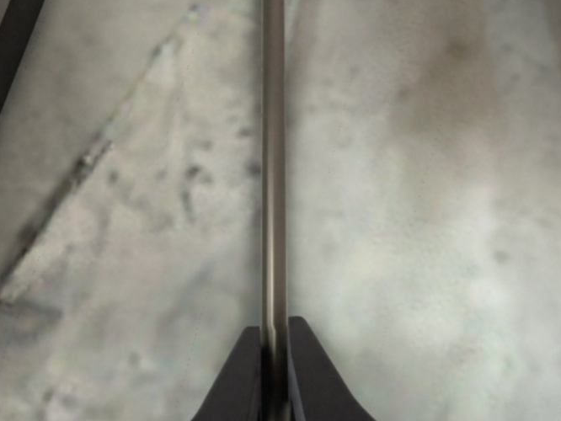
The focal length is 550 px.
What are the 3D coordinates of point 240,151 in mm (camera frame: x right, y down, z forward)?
(-9, -14, 129)

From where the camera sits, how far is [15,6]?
0.130 metres

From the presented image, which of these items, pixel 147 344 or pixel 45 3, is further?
pixel 45 3

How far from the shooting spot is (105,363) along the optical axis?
119mm

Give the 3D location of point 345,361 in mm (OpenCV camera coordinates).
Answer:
(14, 32, 117)

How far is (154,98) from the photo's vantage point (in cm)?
13.4

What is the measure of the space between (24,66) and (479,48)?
113 millimetres

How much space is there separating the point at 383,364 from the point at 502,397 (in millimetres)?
25

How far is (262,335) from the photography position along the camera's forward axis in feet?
0.373

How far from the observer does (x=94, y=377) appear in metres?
0.118

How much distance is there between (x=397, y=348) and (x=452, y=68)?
6.8cm

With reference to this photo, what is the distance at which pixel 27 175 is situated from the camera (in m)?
0.130

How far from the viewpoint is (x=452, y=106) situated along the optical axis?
0.426 feet

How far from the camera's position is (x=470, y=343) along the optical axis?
0.117m

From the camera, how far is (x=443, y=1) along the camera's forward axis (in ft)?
0.449

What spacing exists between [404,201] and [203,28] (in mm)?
66

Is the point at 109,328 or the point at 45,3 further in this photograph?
the point at 45,3

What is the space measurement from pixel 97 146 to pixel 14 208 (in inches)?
0.94

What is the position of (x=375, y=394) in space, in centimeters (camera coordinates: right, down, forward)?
(2.0, 3.9, 11.5)

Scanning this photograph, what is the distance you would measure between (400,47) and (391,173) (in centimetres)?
3.2
